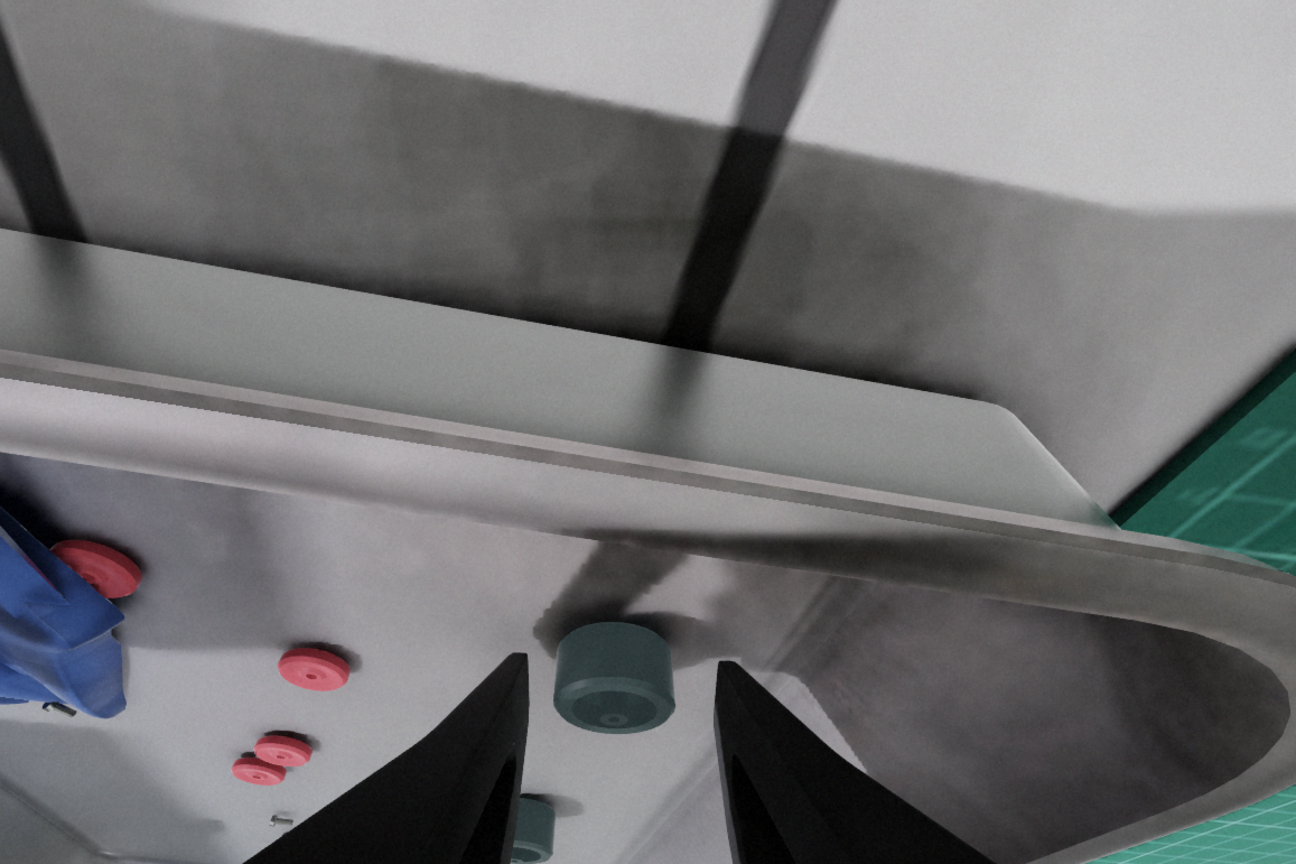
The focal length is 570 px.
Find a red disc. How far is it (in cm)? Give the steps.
Pixel: (126, 578)
Edges: (73, 540), (133, 592)
Size in pixels = √((133 − 73)² + (592 − 540)²) = 79 px
Real size ≈ 1.3 cm
Depth = focal length × real size ÷ size in pixels = 570 × 1.3 ÷ 79 = 9.4 cm
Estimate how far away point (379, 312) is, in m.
0.057
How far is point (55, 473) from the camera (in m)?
0.084
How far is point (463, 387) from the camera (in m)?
0.048
